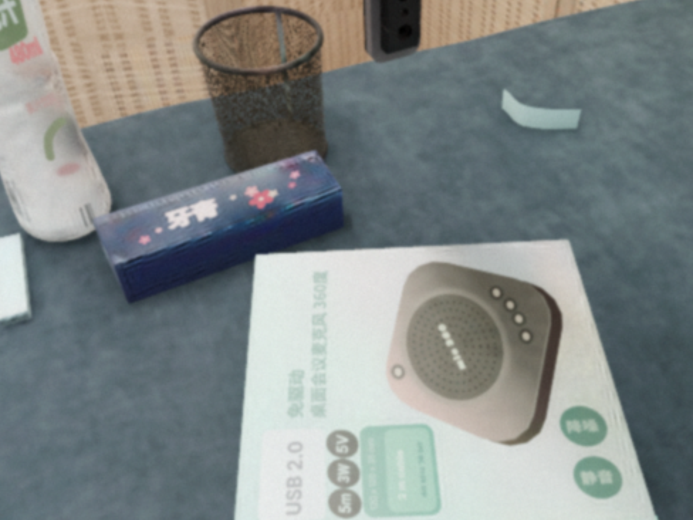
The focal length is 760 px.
Farther one, the speaker box @ (499,480) or the white bottle @ (29,104)?
white bottle
Depth estimate for the long dark blue box @ (192,219), please. Measure in centimetres. Leave out the unit.
50.8
Camera-wise, pixel (575,313) or the small white block @ (7,246), which is closer?
pixel (575,313)
Compare the depth of the dark mesh pen holder @ (239,164) and pixel (208,235). Which is farther?
dark mesh pen holder @ (239,164)
Please give distance of the small white block @ (7,246) from pixel (344,425). Measure in centimetres. Leave out the unit.
33.5
How far is the speaker box @ (499,480) away from the white bottle @ (29,104), in centimetres? Leave out the unit.
36.2
The dark mesh pen holder @ (239,164) is how far from the long dark blue box @ (192,219), in centimetres? Leave out the unit.
9.5
Distance from camera to the light teal strip @ (558,122): does it exceed 100 cm? Return a boolean.
false
